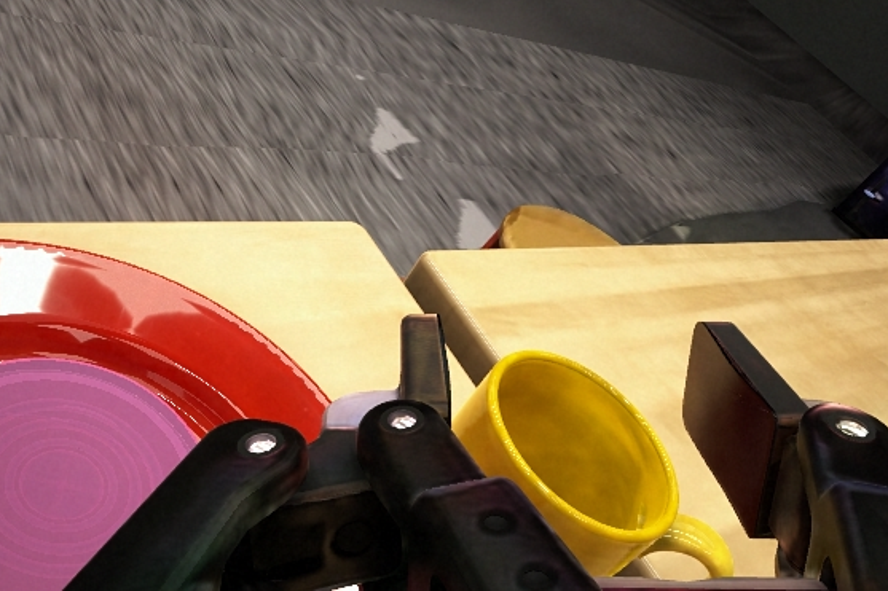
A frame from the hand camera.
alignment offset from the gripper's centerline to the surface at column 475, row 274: 2.2 cm to the right, 13.0 cm down.
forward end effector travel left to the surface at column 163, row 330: 19.6 cm.
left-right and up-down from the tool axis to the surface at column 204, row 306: 11.7 cm to the left, 7.6 cm down.
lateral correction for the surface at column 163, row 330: Left.
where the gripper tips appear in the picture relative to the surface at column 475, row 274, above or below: Below.
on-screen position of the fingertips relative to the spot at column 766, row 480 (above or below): Above.
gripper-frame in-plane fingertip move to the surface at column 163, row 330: 13.2 cm to the left, 8.0 cm down.
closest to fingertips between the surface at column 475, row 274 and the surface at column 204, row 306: The surface at column 204, row 306.
